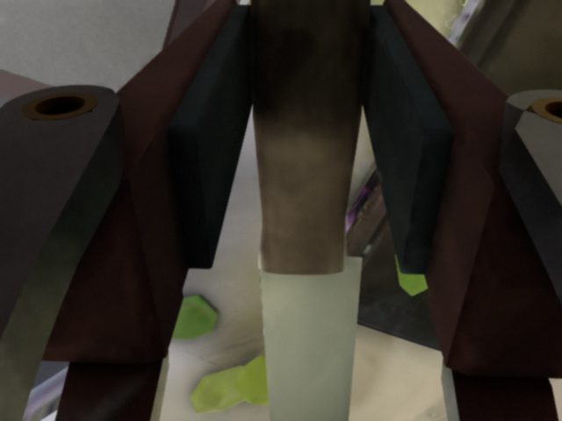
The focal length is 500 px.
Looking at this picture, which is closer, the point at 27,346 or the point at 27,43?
the point at 27,346

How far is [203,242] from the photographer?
6.0cm

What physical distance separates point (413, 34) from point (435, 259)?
0.128 ft

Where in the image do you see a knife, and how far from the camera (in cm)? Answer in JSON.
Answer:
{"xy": [298, 85], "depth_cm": 9.6}

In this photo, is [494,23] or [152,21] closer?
[494,23]

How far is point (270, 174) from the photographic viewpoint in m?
0.11

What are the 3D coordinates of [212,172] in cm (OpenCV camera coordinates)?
(-0.8, -0.5, 6.1)

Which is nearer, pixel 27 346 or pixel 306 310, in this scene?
pixel 27 346

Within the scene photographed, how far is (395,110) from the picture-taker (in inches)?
2.63

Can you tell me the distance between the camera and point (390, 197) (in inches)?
2.74

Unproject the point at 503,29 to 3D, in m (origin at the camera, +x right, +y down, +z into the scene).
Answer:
(0.101, -0.082, 0.226)

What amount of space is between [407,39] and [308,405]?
0.12 metres

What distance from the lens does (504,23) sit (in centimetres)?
22.6

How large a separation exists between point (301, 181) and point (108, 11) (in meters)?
0.63

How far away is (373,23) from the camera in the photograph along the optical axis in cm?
9.1

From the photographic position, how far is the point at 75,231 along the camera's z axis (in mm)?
31

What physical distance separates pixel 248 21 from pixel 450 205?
6.3cm

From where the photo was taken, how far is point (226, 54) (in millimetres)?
72
